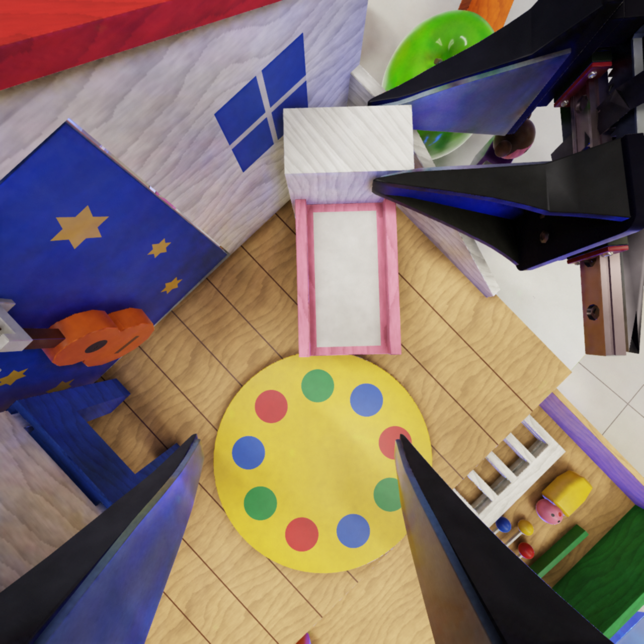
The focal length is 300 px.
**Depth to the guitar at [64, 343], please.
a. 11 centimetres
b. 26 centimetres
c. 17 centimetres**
a.

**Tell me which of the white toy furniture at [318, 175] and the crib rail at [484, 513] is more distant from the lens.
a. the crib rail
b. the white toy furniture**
a.

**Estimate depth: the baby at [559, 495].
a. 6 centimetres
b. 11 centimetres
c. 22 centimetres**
c.

